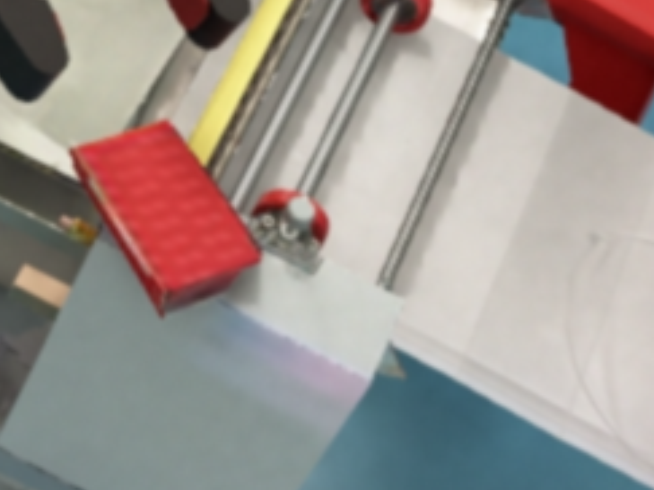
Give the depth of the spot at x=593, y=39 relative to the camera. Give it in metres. 2.43
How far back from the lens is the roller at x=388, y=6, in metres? 1.85
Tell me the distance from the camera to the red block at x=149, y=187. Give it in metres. 1.59
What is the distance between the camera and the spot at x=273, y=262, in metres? 1.62
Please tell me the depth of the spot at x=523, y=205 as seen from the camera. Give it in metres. 1.82
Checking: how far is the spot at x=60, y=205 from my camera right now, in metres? 1.74
